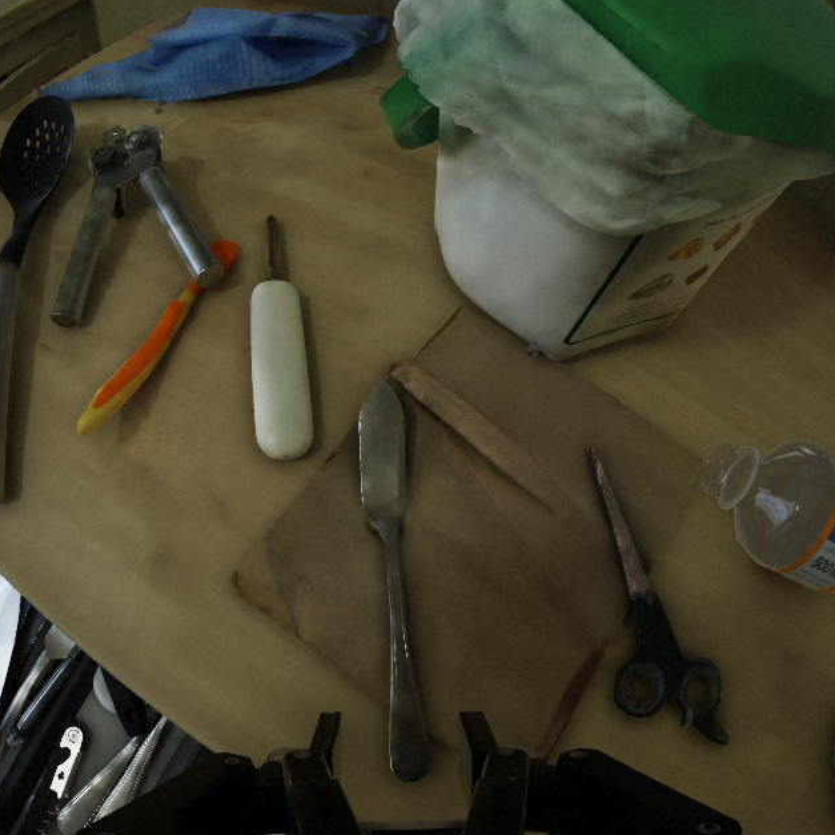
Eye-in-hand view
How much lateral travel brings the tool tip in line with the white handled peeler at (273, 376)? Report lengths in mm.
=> left 62 mm
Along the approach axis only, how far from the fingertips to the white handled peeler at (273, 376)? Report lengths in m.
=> about 0.097 m
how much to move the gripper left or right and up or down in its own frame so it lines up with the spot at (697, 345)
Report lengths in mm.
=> right 202 mm and up 183 mm
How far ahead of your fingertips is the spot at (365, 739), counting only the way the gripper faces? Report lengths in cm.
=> about 5.1 cm
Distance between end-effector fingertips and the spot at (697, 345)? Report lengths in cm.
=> about 31.3 cm
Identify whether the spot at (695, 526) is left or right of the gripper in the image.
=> right
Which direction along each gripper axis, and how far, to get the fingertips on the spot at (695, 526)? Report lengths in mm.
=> right 165 mm, up 66 mm and forward 103 mm
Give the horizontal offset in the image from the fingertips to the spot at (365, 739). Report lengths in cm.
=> left 1.4 cm
